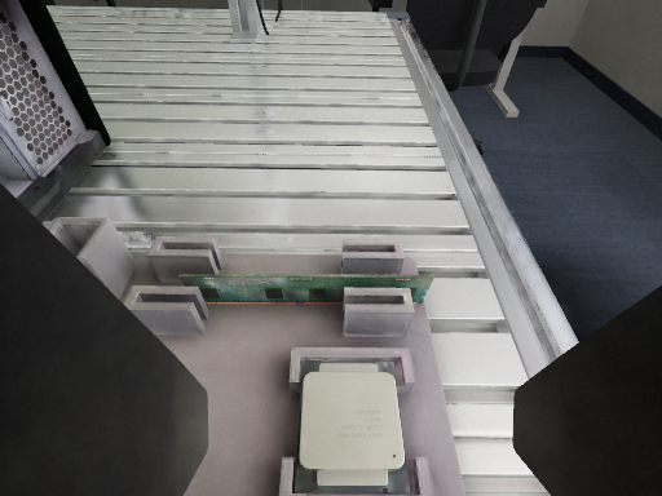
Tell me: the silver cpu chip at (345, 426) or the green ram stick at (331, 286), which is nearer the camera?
silver cpu chip
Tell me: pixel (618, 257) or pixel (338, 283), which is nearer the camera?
pixel (338, 283)
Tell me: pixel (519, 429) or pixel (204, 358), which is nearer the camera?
pixel (519, 429)
